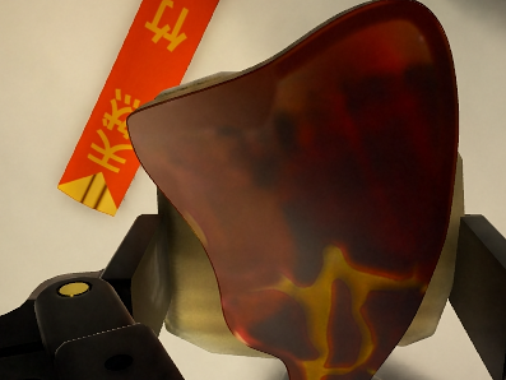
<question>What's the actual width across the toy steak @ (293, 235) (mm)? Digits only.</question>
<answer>55</answer>
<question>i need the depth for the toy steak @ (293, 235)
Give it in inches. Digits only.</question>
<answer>4.9</answer>
